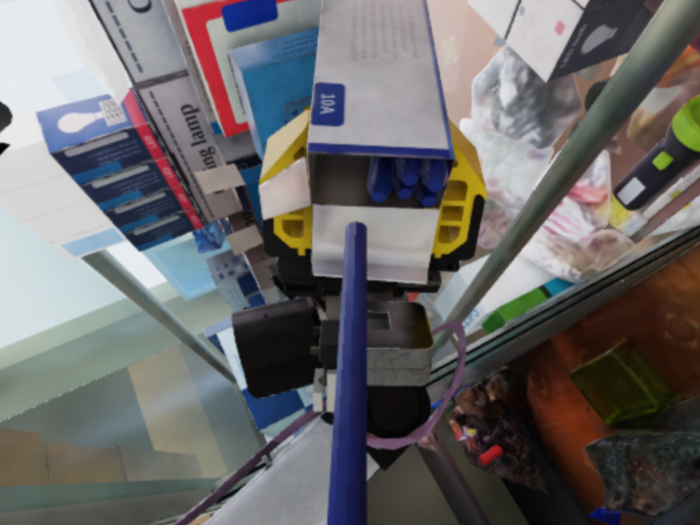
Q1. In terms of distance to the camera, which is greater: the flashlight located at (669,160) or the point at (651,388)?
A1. The point at (651,388)

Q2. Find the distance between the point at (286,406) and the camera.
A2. 74.8 centimetres

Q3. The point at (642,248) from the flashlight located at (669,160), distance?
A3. 59.8 centimetres

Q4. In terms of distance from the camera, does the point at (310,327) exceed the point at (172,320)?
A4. No

